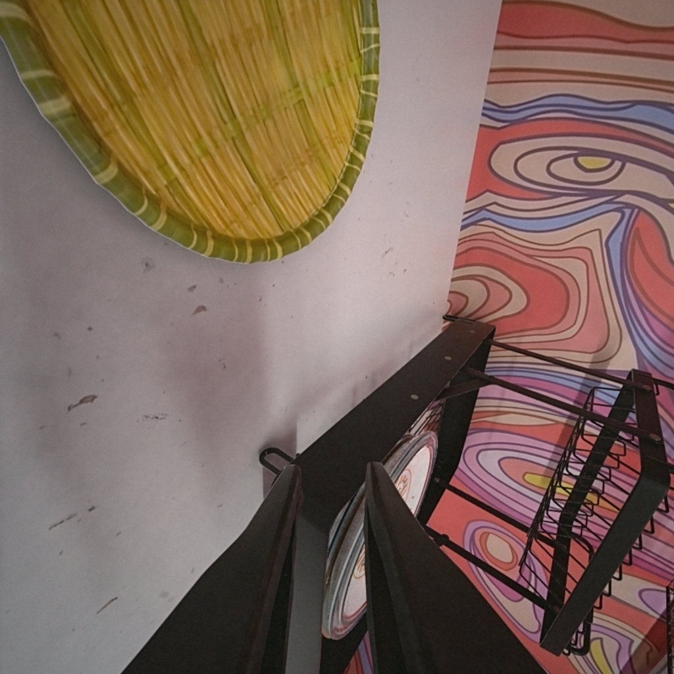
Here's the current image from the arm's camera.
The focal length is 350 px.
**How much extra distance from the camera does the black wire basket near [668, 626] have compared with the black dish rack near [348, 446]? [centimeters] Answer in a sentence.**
Measured from the camera, the black wire basket near [668, 626] sits behind the black dish rack near [348, 446] by 17.8 centimeters.

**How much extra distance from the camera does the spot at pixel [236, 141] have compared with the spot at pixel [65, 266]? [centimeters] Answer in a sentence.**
Measured from the camera, the spot at pixel [236, 141] sits behind the spot at pixel [65, 266] by 3.3 centimeters.

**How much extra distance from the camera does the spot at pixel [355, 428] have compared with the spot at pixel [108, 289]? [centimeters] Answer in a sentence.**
Measured from the camera, the spot at pixel [355, 428] sits behind the spot at pixel [108, 289] by 14.0 centimeters.

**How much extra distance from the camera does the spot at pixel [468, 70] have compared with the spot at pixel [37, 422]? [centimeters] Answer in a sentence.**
Measured from the camera, the spot at pixel [468, 70] sits behind the spot at pixel [37, 422] by 22.3 centimeters.

